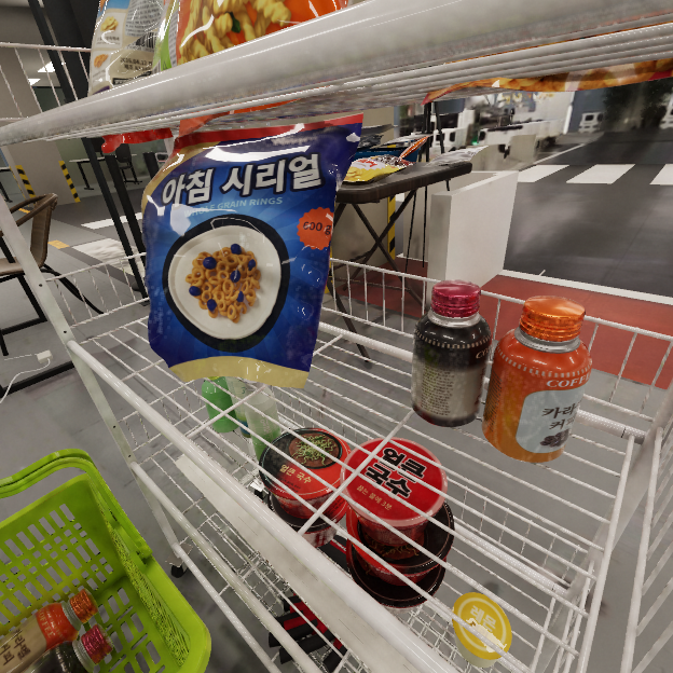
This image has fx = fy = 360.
<question>So which is further, the dark drink container at pixel (442, 396) or the orange drink container at pixel (540, 425)? Reply in plain English.</question>
<answer>The dark drink container is deeper.</answer>
<question>depth from camera for the snack rack at pixel (372, 610)
Reply in plain English.</question>
<answer>The depth is 209 mm.</answer>
<question>the green basket at pixel (189, 632) vs the point at (509, 545), which is further away
Reply in plain English.</question>
<answer>The point at (509, 545) is farther.</answer>
<question>Checking: how far is the folding table at pixel (346, 195) from my camera right now? Reply in plain English.</question>
<answer>It's roughly 1128 mm from the lens.</answer>
<question>hey which is further back, the point at (361, 305) or the point at (313, 602)
Reply in plain English.</question>
<answer>The point at (361, 305), I'd say.</answer>
<question>What's the camera depth reading for the point at (484, 557)? Reply in plain English.</question>
<answer>Close to 836 mm.</answer>
